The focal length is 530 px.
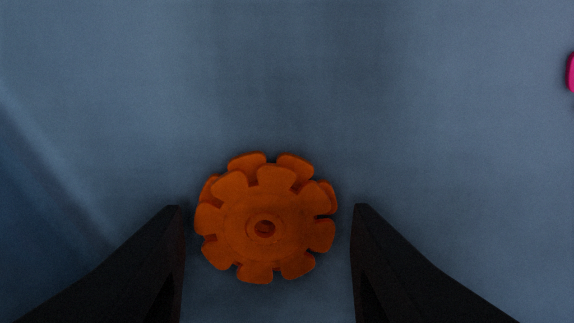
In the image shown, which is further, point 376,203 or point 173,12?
point 376,203

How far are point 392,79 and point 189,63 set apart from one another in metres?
0.04

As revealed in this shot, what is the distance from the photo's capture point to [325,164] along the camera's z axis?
0.389ft

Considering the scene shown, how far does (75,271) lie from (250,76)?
0.06 m

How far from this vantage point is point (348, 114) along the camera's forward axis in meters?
0.11

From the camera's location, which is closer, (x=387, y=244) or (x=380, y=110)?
(x=387, y=244)

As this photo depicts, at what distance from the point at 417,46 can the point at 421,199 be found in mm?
37

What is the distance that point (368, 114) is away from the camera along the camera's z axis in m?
0.11

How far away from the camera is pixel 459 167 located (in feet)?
0.39

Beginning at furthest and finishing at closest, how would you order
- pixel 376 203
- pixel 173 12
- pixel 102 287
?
1. pixel 376 203
2. pixel 173 12
3. pixel 102 287

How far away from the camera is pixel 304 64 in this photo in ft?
0.35

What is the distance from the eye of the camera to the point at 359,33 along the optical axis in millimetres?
105

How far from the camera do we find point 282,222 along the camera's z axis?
0.12 meters

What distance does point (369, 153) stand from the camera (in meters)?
0.12

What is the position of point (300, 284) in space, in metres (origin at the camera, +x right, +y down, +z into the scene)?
(0.003, 0.031, 0.134)

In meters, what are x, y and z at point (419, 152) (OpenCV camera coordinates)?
(0.029, -0.002, 0.118)

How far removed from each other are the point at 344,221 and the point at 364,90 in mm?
33

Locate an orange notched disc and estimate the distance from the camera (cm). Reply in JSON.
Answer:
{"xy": [296, 223], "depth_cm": 12.1}
